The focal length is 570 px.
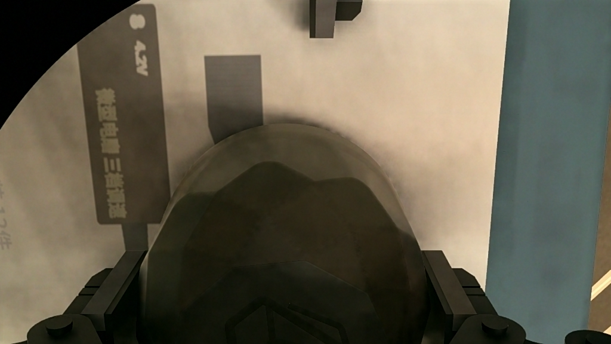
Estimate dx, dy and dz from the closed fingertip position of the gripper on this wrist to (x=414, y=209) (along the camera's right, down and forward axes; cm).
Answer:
(4.1, -1.8, 2.3)

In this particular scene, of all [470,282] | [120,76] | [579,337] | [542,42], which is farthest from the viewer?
[542,42]

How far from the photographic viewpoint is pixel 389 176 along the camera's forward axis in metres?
0.182

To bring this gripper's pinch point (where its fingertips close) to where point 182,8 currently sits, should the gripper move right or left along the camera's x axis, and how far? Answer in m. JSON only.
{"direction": "left", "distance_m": 0.030}

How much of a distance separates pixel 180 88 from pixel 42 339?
8.8 cm

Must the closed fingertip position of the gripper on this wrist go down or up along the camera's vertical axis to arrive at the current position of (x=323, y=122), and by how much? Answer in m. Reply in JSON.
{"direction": "up", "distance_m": 0.046}

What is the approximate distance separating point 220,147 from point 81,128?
4.9 cm

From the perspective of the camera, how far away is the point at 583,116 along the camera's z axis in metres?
0.218

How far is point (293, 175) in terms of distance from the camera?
5.07 inches

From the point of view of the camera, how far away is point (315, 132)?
0.164 meters

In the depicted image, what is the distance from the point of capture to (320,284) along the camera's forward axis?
4.52 inches

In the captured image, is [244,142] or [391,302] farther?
[244,142]

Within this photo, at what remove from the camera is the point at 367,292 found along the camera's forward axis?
0.379 feet

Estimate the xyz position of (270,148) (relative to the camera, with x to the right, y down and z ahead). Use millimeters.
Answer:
(-9, -6, 146)

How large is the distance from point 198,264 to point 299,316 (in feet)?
0.076

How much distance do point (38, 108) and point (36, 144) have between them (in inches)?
0.46

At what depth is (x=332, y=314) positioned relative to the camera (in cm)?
11.6

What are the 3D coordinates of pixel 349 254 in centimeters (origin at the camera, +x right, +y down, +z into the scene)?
(0.9, 1.7, 11.7)

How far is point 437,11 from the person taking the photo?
16.9 cm

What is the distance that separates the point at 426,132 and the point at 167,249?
0.299 feet

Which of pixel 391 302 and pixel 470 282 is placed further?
pixel 470 282

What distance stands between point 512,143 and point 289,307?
0.140 metres

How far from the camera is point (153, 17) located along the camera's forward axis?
0.170 m

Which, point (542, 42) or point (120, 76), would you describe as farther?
point (542, 42)

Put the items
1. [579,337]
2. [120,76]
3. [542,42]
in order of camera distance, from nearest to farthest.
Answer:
[579,337] < [120,76] < [542,42]

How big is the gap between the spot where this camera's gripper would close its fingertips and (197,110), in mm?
59

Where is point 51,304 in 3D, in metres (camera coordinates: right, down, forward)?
(-0.086, 0.045, 0.195)
